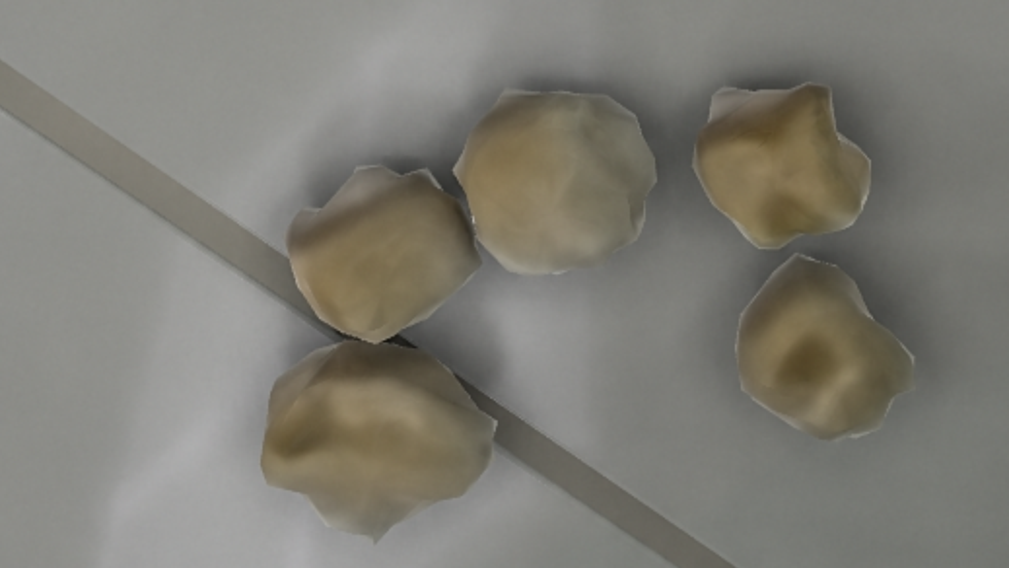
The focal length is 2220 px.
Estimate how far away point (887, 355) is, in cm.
16.2
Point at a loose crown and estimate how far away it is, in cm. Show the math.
Location: (829, 345)
Edge pixels: (754, 297), (887, 412)
Span in pixels = √((887 − 754)² + (412 − 297)²) = 176 px
True span ≈ 1.3 cm
Distance = focal length × true span / span in pixels = 2220 × 1.3 / 176 = 16.4 cm
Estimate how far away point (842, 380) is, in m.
0.16
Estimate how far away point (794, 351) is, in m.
0.16
